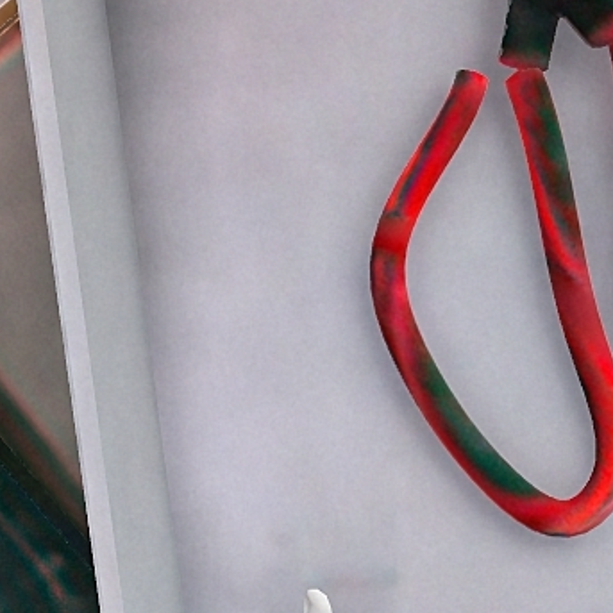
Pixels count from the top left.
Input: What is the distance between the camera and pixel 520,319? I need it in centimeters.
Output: 25.7 centimeters
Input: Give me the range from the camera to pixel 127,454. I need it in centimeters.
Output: 21.9 centimeters
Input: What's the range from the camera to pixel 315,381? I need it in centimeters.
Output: 25.8 centimeters
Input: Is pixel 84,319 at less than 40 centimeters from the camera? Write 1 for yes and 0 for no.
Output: 1
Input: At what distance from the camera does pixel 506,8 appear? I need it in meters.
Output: 0.255 meters
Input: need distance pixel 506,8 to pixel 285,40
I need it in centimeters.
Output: 4.0 centimeters
